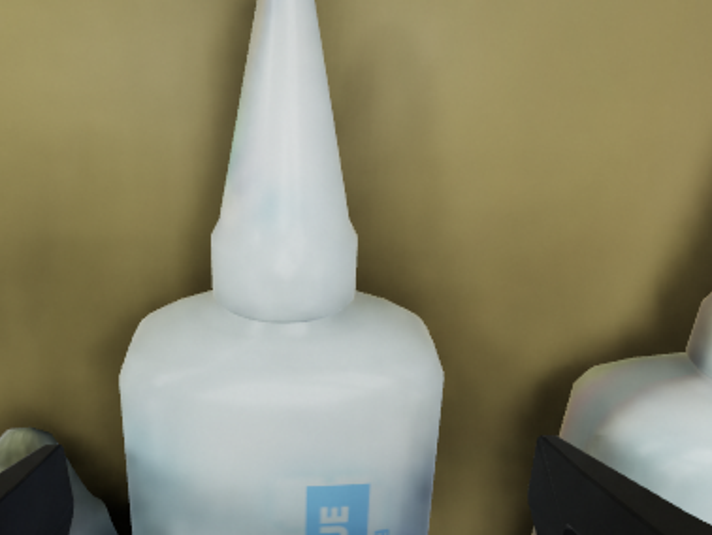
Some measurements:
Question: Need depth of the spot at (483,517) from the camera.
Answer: 16.6 cm.

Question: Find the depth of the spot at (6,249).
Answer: 12.9 cm.

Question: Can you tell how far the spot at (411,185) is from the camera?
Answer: 13.3 cm.

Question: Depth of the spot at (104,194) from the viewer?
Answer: 12.7 cm.

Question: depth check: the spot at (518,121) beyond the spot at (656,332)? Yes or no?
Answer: No.

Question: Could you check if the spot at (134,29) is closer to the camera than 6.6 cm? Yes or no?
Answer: No.

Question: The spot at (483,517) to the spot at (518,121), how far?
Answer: 9.4 cm.

